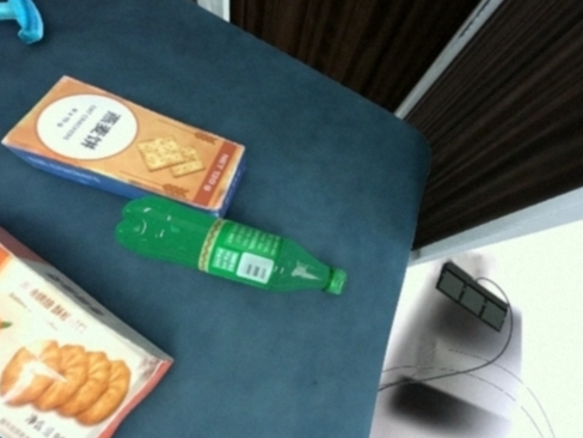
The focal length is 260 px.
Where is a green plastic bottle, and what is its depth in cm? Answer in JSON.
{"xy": [184, 241], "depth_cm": 24.9}
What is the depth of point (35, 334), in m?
0.20
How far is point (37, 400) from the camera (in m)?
0.19
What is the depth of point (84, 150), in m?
0.26
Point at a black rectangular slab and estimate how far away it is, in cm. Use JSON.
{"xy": [454, 277], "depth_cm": 129.2}
